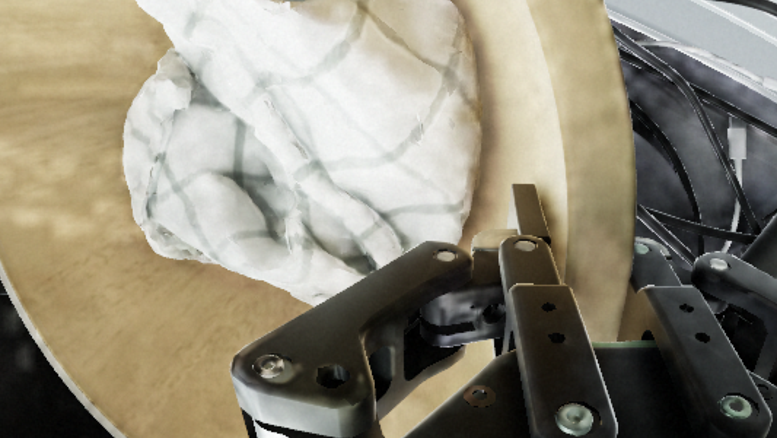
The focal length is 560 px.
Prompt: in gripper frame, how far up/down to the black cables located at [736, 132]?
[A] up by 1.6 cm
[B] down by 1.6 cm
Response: B

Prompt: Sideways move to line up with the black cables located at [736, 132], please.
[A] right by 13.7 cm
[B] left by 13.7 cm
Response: A

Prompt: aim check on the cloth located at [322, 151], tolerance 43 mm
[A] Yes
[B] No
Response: B

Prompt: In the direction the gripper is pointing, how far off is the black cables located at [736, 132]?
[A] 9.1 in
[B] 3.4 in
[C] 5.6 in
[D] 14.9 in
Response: C

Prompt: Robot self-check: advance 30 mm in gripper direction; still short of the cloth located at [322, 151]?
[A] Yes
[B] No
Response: A

